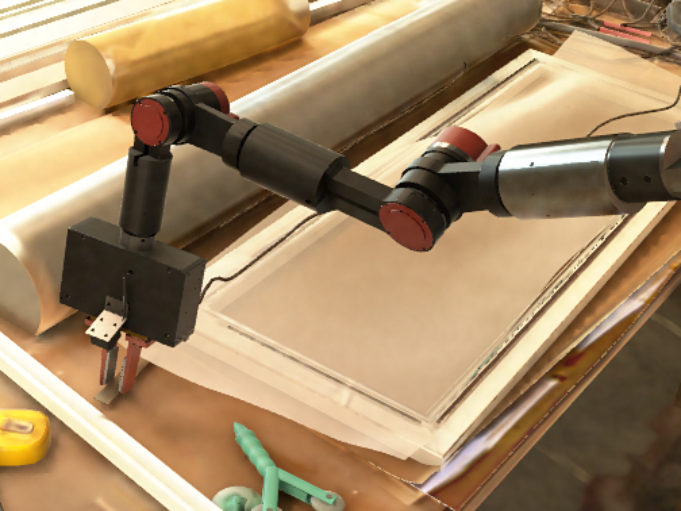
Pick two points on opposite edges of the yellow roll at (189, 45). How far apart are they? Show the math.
Real size ~ 10.8 cm
Edges: (177, 9), (199, 75)
Apparent size = sqrt((199 - 177)**2 + (75 - 9)**2) = 70 px
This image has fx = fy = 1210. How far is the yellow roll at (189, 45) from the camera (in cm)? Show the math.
Depth = focal length * real size / apparent size = 1210 * 10.8 / 70 = 186.7 cm
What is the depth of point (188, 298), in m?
1.236
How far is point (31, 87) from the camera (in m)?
1.830
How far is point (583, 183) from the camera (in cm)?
97.3
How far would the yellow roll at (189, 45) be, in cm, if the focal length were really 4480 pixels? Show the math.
Depth = focal length * real size / apparent size = 4480 * 10.8 / 70 = 691.2 cm
